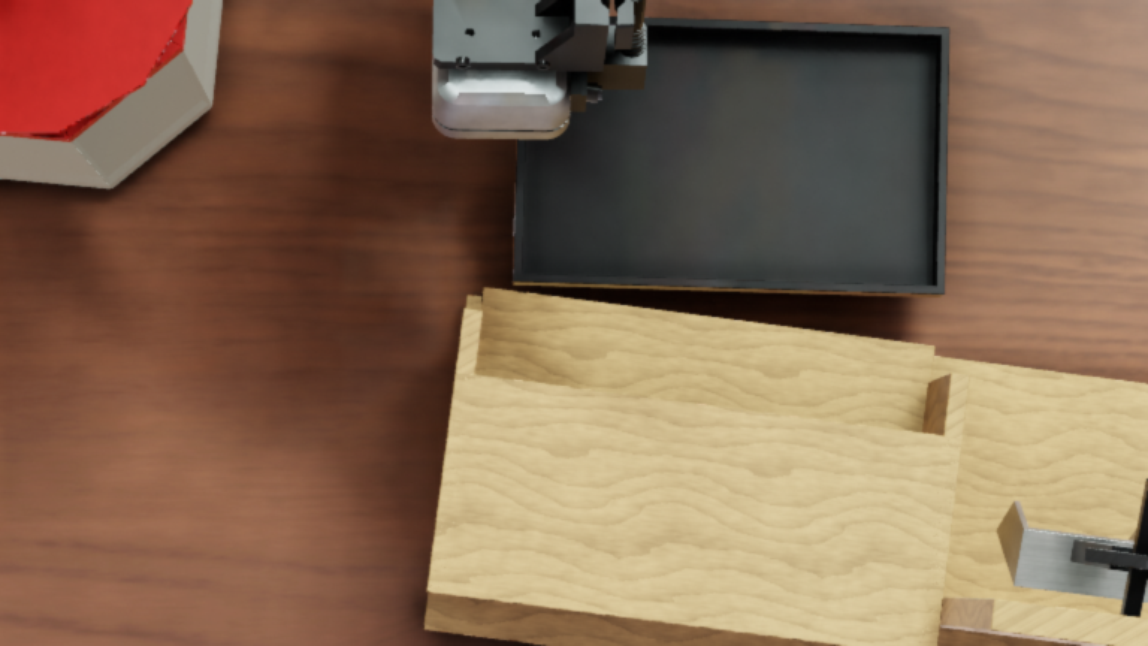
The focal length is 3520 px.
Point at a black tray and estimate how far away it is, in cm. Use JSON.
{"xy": [721, 102], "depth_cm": 118.5}
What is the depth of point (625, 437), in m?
1.099
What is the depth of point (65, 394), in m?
1.198
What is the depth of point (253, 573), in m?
1.196
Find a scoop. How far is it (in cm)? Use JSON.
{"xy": [1069, 567], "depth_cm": 109.6}
